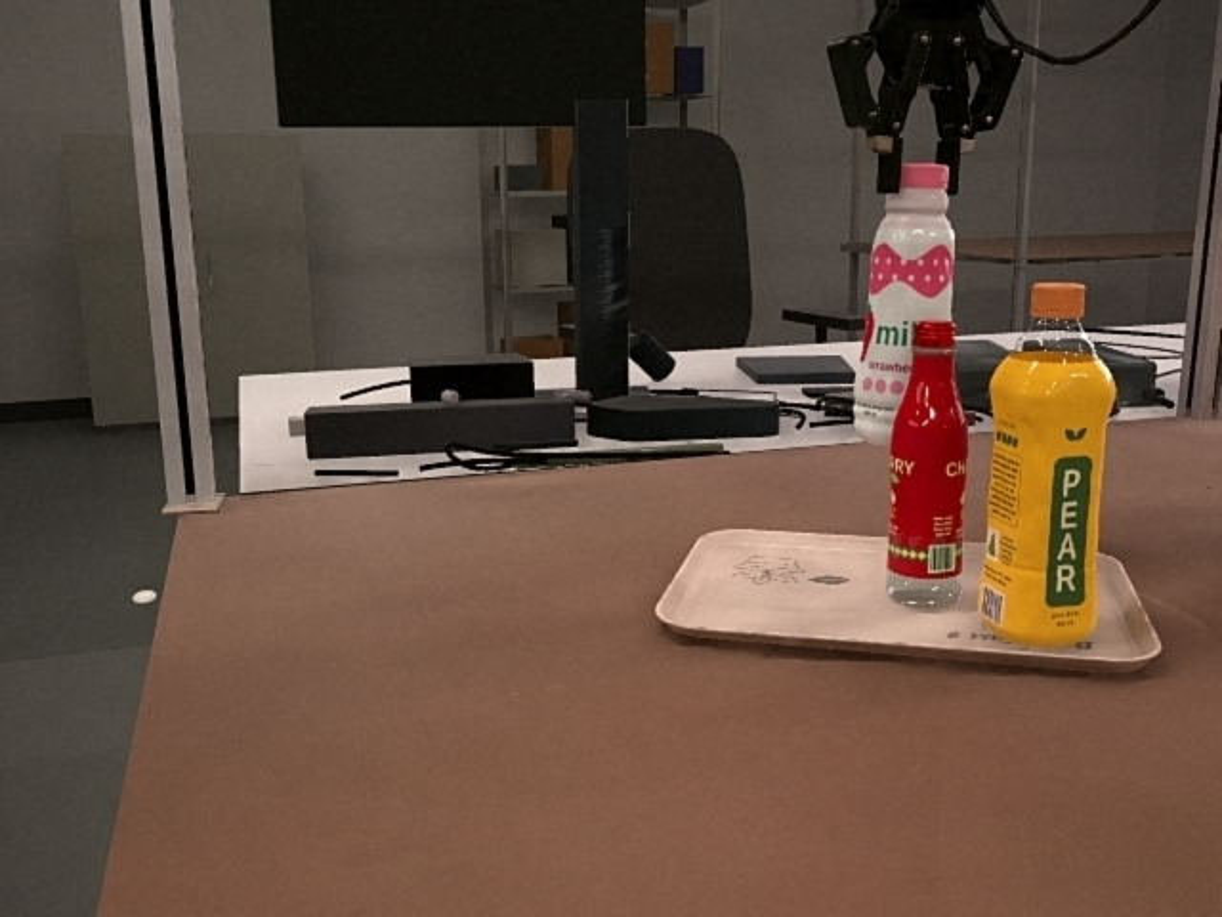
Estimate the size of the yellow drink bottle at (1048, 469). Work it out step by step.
Actual size ≈ 19.7 cm
Edges: (1039, 647), (1056, 319)
Apparent size = sqrt((1056 - 1039)^2 + (647 - 319)^2) = 328 px
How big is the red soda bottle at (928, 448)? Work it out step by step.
Actual size ≈ 17.3 cm
Edges: (922, 609), (933, 347)
Apparent size = sqrt((933 - 922)^2 + (609 - 347)^2) = 262 px
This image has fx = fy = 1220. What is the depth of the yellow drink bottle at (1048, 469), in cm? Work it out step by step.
Distance = focal length * actual size / apparent size = 1220 * 19.7 / 328 = 73.3 cm
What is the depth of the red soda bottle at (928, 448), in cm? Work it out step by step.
Distance = focal length * actual size / apparent size = 1220 * 17.3 / 262 = 80.6 cm
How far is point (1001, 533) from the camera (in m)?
0.748
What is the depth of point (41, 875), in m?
1.821
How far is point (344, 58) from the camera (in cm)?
131.0
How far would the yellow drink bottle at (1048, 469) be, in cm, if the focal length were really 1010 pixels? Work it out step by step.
Distance = focal length * actual size / apparent size = 1010 * 19.7 / 328 = 60.7 cm
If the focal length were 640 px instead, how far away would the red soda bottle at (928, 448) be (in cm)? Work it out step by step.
Distance = focal length * actual size / apparent size = 640 * 17.3 / 262 = 42.3 cm
